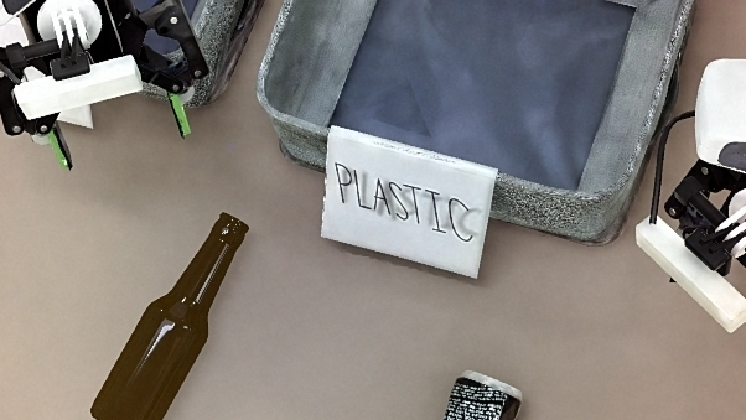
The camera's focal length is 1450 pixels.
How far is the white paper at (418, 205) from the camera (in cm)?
108.8
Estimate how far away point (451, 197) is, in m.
1.049
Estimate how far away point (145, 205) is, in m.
1.197
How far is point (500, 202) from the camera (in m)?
1.061
